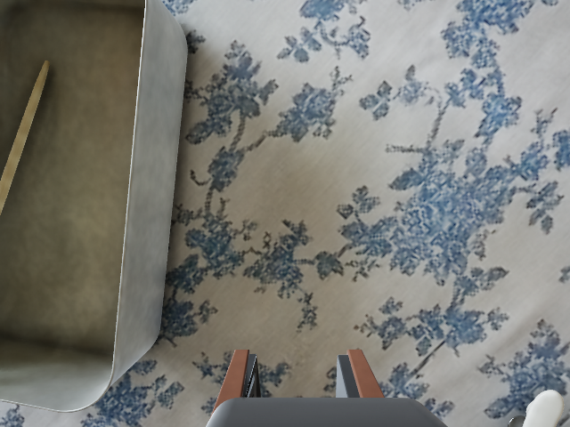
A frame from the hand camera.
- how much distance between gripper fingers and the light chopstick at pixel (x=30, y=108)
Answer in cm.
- 21.5cm
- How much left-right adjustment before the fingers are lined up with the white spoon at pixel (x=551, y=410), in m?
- right: 0.134m
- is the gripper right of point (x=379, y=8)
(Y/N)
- N
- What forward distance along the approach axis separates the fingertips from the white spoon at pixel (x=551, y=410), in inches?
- 2.6in
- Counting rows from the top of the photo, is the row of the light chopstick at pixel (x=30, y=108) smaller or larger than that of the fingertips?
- smaller
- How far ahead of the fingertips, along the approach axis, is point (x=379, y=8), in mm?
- 130mm
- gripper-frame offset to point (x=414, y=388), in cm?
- right: 7.3cm / down: 7.3cm / forward: 9.2cm
